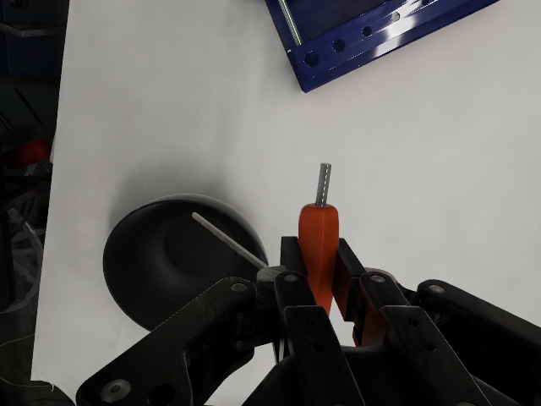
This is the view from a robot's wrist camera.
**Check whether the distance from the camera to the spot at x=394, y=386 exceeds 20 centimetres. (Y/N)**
N

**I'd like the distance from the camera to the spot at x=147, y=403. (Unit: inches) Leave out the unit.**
2.7

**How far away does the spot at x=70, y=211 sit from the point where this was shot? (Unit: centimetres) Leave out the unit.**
37.2

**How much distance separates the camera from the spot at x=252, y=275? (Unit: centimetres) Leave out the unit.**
39.2

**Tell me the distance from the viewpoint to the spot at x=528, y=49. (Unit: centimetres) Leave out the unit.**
32.1

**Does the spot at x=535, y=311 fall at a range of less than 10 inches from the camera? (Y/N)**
N

